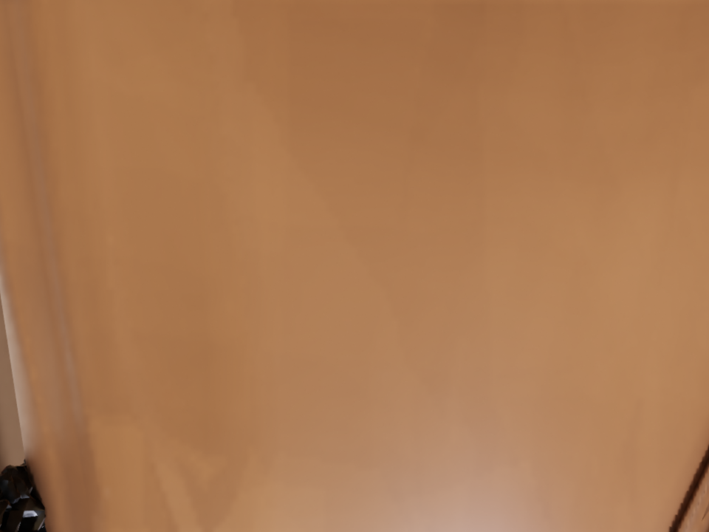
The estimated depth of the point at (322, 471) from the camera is 2.4 in.
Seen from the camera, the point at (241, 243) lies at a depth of 2.0 in.
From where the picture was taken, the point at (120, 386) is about 2.5 in away.
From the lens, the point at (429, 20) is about 1.7 in away.
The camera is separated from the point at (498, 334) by 2.1 in.
